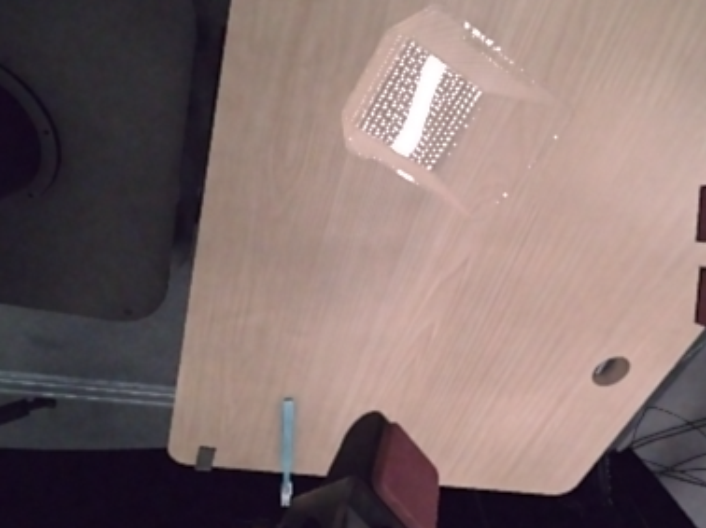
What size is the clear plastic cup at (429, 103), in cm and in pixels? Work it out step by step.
True size: about 12.9 cm
Edges: (371, 58), (524, 176)
Size in pixels = sqrt((524 - 371)^2 + (176 - 58)^2) = 193 px
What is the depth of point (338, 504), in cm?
8.3
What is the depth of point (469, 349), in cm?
46.3
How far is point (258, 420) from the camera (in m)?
0.477
